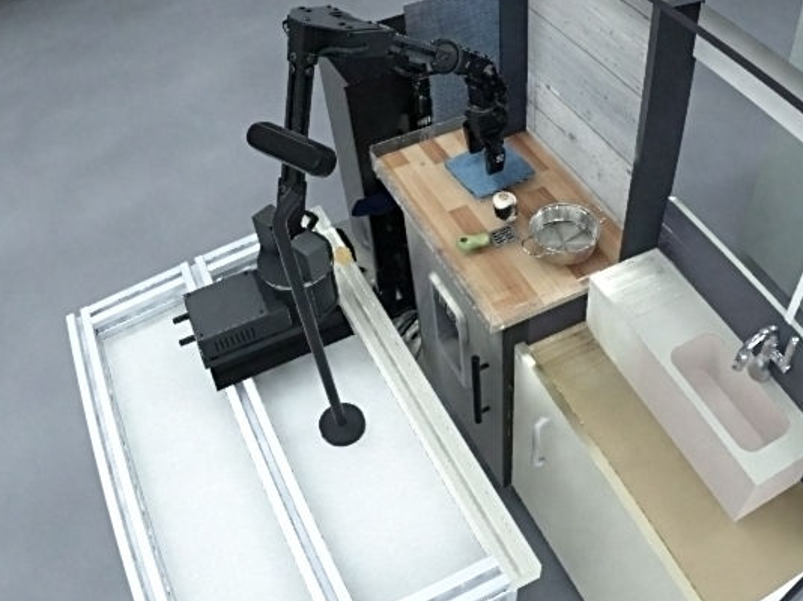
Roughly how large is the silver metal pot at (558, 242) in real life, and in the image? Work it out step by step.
Real size: about 9.5 cm
Edge pixels: (531, 219), (596, 241)
Size in pixels = sqrt((596 - 531)^2 + (241 - 219)^2) = 69 px
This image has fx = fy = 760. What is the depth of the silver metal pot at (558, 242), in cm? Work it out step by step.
Distance = focal length * real size / size in pixels = 760 * 9.5 / 69 = 104.6 cm
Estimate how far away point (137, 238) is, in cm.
184.0
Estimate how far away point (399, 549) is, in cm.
84.0
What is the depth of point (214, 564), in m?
0.837
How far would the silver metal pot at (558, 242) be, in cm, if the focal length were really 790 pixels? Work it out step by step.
Distance = focal length * real size / size in pixels = 790 * 9.5 / 69 = 108.8 cm
